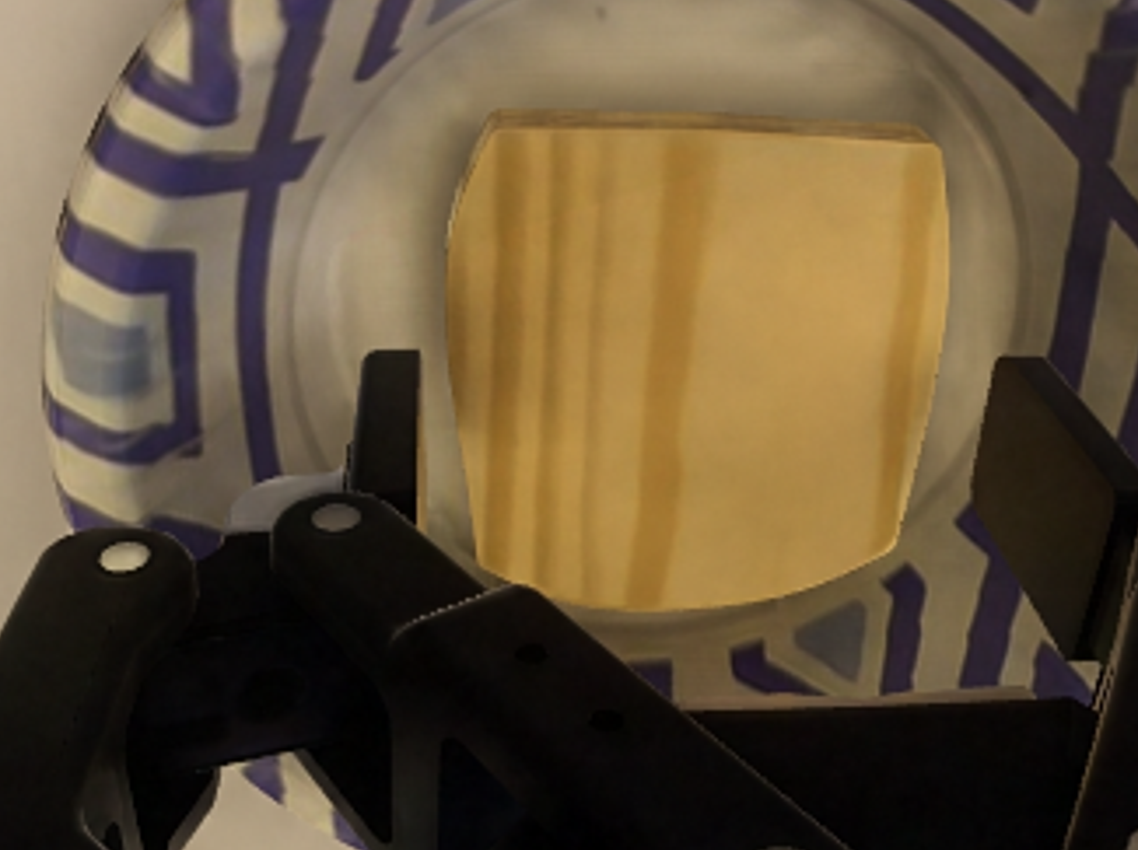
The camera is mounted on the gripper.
Is the wooden block at (628, 393) more than 10 cm in width?

no

Estimate the distance between the camera and the wooden block at (628, 393). In cm, please. Tell me briefly.

Close to 17.4 cm.

